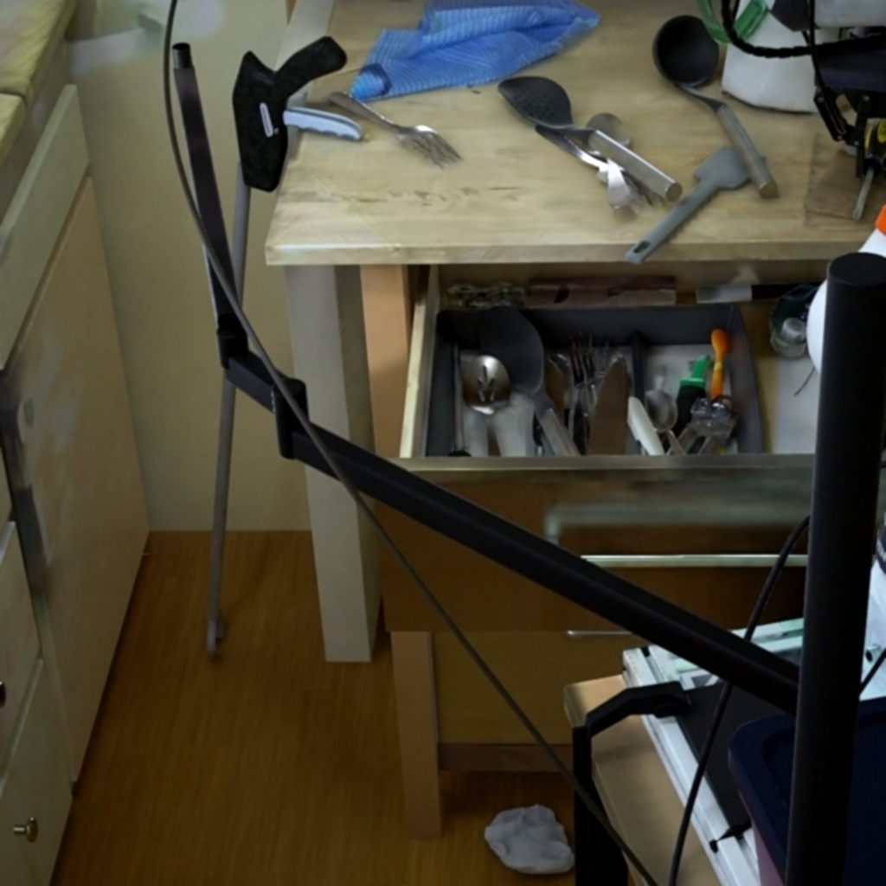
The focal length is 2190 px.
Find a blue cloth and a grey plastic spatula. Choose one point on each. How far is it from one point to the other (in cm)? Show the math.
Blue cloth: pixel (451, 48), depth ~ 260.1 cm
Grey plastic spatula: pixel (726, 169), depth ~ 233.0 cm
Offset across the image ~ 34.1 cm
Depth offset = 260.1 - 233.0 = 27.1 cm
Distance = sqrt(offset across the image**2 + depth offset**2) = sqrt(34.1**2 + 27.1**2) = 43.6 cm
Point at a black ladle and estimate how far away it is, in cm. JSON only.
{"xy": [676, 56], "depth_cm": 252.7}
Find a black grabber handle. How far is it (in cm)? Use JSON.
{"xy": [261, 113], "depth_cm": 246.7}
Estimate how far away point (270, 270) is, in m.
3.074
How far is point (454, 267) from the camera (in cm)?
250.3
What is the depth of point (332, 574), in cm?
299.3
